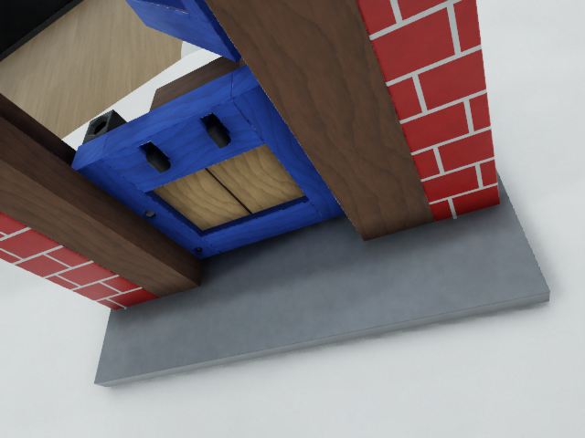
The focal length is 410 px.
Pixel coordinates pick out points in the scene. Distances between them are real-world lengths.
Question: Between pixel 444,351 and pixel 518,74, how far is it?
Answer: roughly 147 mm

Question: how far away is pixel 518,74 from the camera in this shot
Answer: roughly 210 mm

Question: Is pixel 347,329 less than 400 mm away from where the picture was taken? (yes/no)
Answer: yes

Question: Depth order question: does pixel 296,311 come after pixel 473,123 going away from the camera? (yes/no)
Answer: yes

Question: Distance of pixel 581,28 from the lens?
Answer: roughly 207 mm

